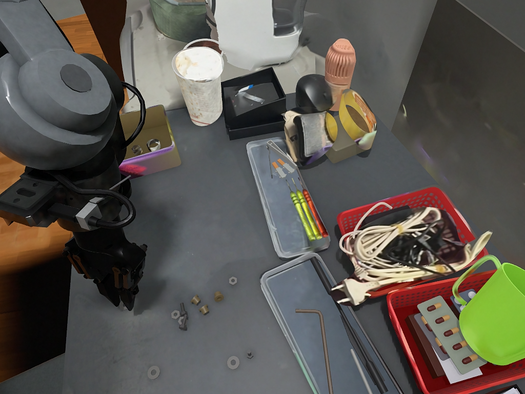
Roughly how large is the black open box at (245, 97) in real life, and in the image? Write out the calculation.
True size ≈ 12.5 cm
Edges: (222, 103), (283, 90)
Size in pixels = √((283 - 222)² + (103 - 90)²) = 62 px
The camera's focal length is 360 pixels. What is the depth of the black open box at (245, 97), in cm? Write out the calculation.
Depth = focal length × true size / size in pixels = 360 × 12.5 / 62 = 72.6 cm
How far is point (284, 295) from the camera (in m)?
0.511
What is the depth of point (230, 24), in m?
0.720
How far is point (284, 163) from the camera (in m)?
0.648
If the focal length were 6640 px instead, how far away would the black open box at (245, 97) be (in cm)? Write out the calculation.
Depth = focal length × true size / size in pixels = 6640 × 12.5 / 62 = 1338.7 cm
